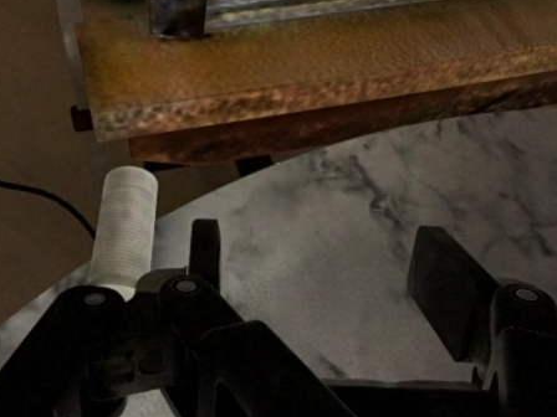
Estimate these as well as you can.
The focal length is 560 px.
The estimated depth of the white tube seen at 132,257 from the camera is 25.7 cm.
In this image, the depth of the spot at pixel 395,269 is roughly 30.8 cm.
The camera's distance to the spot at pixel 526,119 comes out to 38.8 cm.
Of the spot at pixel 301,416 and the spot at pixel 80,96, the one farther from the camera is the spot at pixel 80,96.
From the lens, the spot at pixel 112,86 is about 38.8 cm away.
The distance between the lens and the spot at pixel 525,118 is 38.8 cm.
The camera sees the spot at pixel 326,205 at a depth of 32.6 cm.
